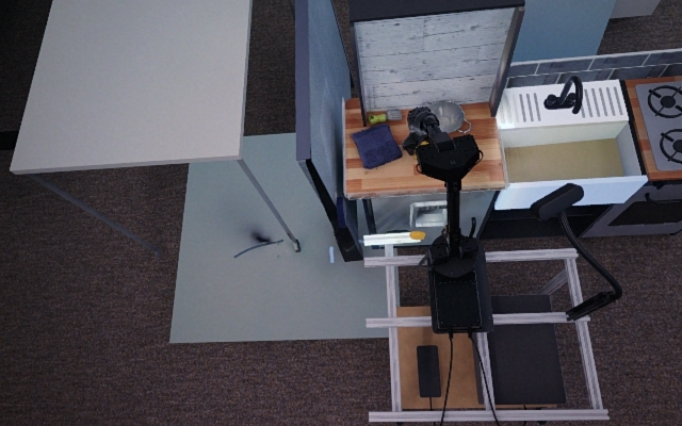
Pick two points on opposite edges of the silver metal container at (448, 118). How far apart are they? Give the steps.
True span ≈ 11.3 cm
Opposite edges: (435, 101), (463, 132)
Span in pixels = √((463 - 435)² + (132 - 101)²) = 42 px
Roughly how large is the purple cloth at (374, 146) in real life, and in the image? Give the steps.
True span ≈ 9.8 cm
Opposite edges: (358, 153), (394, 139)
Span in pixels = √((394 - 358)² + (153 - 139)²) = 39 px
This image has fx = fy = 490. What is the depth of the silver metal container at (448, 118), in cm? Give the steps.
Depth = focal length × true span / span in pixels = 490 × 11.3 / 42 = 131.8 cm
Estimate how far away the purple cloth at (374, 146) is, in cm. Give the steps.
Depth = focal length × true span / span in pixels = 490 × 9.8 / 39 = 123.1 cm
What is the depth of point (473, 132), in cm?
127.2
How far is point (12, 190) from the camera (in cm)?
201.4
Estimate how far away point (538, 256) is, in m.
1.14
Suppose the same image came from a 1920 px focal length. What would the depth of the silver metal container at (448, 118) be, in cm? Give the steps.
Depth = focal length × true span / span in pixels = 1920 × 11.3 / 42 = 516.6 cm
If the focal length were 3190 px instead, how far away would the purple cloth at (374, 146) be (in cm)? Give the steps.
Depth = focal length × true span / span in pixels = 3190 × 9.8 / 39 = 801.6 cm
